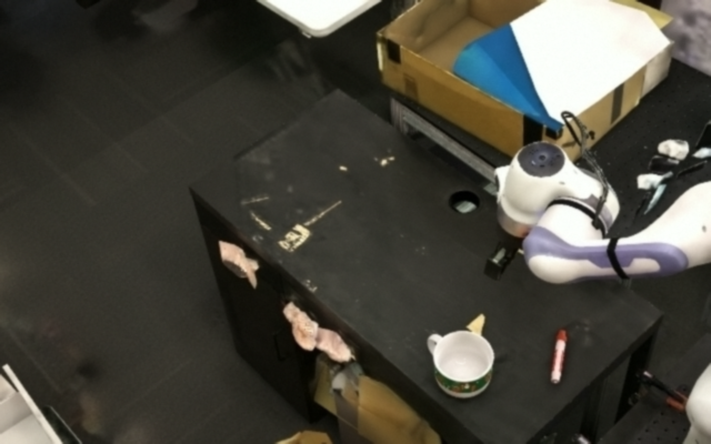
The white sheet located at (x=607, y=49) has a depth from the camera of 7.4 ft.
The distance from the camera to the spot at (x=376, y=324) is 7.1 ft.
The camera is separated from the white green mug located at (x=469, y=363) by 6.8 ft.
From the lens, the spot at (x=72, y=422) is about 9.6 ft away.
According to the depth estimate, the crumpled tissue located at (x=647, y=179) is 7.4 ft from the camera.
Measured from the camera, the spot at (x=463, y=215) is 7.7 ft away.
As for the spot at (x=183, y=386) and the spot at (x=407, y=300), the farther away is the spot at (x=183, y=386).
